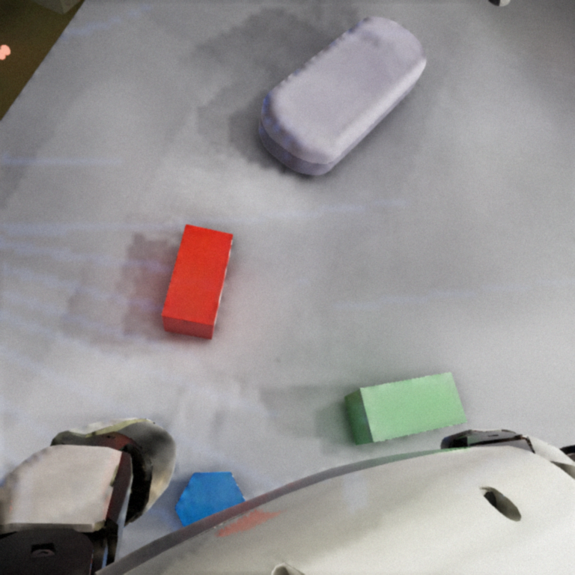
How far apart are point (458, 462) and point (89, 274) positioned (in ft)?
0.838

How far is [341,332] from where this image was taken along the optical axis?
0.289 metres

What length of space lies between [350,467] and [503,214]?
340mm

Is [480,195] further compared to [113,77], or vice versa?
[480,195]

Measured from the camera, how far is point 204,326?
0.246 metres

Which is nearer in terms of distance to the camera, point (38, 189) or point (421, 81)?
point (38, 189)

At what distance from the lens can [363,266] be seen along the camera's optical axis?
1.022 feet

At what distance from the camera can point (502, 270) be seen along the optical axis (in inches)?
13.16

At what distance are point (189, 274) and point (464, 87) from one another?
322 millimetres

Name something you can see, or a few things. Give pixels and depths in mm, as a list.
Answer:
- red rectangular block (200, 287): 251 mm
- grey purple case (356, 87): 323 mm
- green rectangular block (411, 397): 250 mm

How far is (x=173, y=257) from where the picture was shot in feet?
0.939

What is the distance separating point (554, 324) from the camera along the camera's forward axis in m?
0.325

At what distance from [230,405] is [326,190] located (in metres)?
0.171

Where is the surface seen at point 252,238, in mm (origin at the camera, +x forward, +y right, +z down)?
(303, -24, -34)

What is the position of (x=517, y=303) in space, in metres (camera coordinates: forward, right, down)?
(0.325, 0.170, 0.012)

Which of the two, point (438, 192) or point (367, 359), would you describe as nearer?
point (367, 359)

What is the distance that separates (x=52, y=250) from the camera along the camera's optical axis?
0.272 m

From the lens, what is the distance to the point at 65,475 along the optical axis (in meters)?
0.095
